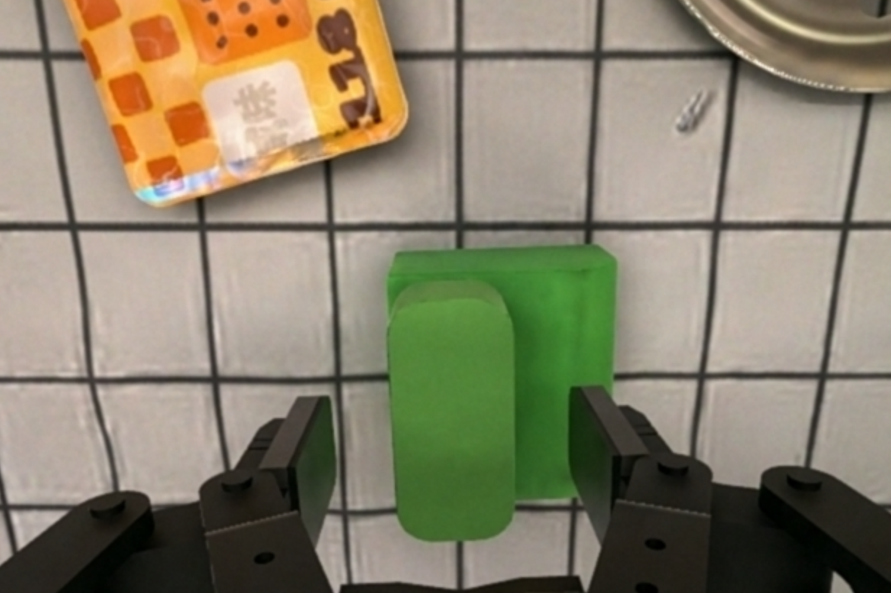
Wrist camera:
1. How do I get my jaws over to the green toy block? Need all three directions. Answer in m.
Right 0.008 m, up 0.001 m, forward 0.006 m
